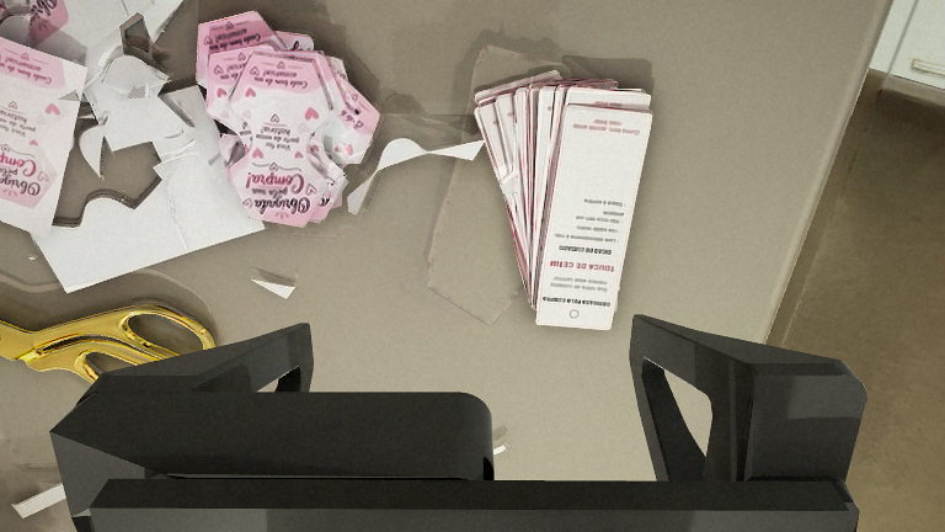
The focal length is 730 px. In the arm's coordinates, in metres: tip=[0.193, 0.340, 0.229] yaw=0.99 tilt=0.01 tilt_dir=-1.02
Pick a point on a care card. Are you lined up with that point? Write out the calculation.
Care card: at (609, 147)
Spot straight below the gripper: (472, 157)
Gap right in the image ~ 0.068 m
Gap up in the image ~ 0.006 m
Image right, in the arm's axes = (cos(yaw), sin(yaw)) = (cos(0.99), sin(0.99)) = (0.549, 0.836)
Image up, in the arm's axes = (-sin(yaw), cos(yaw)) = (-0.836, 0.549)
Move = gap right * image right + gap up * image up = 0.068 * (0.549, 0.836) + 0.006 * (-0.836, 0.549) = (0.032, 0.060) m
Target = tip + move = (0.193, 0.340) + (0.032, 0.060) = (0.225, 0.400) m
Distance to move = sqrt(0.032**2 + 0.060**2) = 0.068 m
Lined up (within 0.02 m)? 0.068 >= 0.02, so no
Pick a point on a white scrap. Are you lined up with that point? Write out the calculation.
White scrap: at (106, 244)
Spot straight below the gripper: (472, 157)
Gap right in the image ~ -0.197 m
Gap up in the image ~ -0.049 m
Image right, in the arm's axes = (cos(yaw), sin(yaw)) = (cos(0.99), sin(0.99)) = (0.549, 0.836)
Image up, in the arm's axes = (-sin(yaw), cos(yaw)) = (-0.836, 0.549)
Move = gap right * image right + gap up * image up = -0.197 * (0.549, 0.836) + (-0.049) * (-0.836, 0.549) = (-0.067, -0.192) m
Target = tip + move = (0.193, 0.340) + (-0.067, -0.192) = (0.126, 0.148) m
Distance to move = sqrt((-0.067)**2 + (-0.192)**2) = 0.203 m
Lined up (within 0.02 m)? 0.203 >= 0.02, so no
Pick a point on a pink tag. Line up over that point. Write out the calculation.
Pink tag: at (222, 69)
Spot straight below the gripper: (472, 157)
Gap right in the image ~ -0.119 m
Gap up in the image ~ 0.044 m
Image right, in the arm's axes = (cos(yaw), sin(yaw)) = (cos(0.99), sin(0.99)) = (0.549, 0.836)
Image up, in the arm's axes = (-sin(yaw), cos(yaw)) = (-0.836, 0.549)
Move = gap right * image right + gap up * image up = -0.119 * (0.549, 0.836) + 0.044 * (-0.836, 0.549) = (-0.102, -0.075) m
Target = tip + move = (0.193, 0.340) + (-0.102, -0.075) = (0.091, 0.265) m
Distance to move = sqrt((-0.102)**2 + (-0.075)**2) = 0.127 m
Lined up before the move (within 0.02 m)? 0.127 >= 0.02, so no
